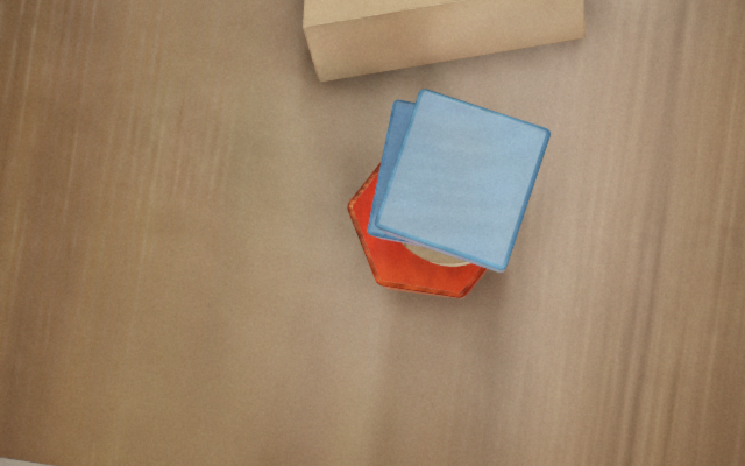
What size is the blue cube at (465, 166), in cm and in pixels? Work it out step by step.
Actual size: about 3.0 cm
Opposite edges: (438, 251), (485, 108)
Size in the image = sqrt((485 - 438)^2 + (251 - 108)^2) = 151 px
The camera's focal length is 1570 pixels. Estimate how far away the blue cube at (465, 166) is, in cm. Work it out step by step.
Distance = focal length * actual size / size in the image = 1570 * 3.0 / 151 = 31.2 cm
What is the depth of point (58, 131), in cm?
44.9
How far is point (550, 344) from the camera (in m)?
0.44
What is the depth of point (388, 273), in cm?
40.0
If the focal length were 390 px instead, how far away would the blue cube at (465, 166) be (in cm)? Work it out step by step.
Distance = focal length * actual size / size in the image = 390 * 3.0 / 151 = 7.7 cm
